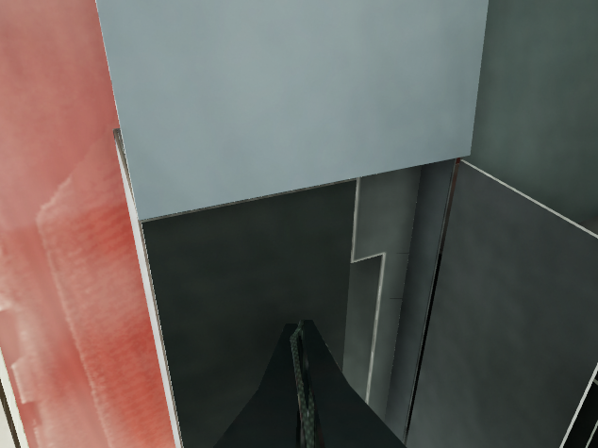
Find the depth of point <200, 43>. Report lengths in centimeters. Roughly 8.3 cm.
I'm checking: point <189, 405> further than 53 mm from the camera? Yes.
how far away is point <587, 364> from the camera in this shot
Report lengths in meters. Roughly 0.098 m.
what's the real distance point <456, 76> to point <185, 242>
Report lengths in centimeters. Roughly 8.3 cm.
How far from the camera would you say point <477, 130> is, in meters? Roughly 0.139 m.
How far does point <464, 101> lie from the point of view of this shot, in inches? Roughly 4.6 in.
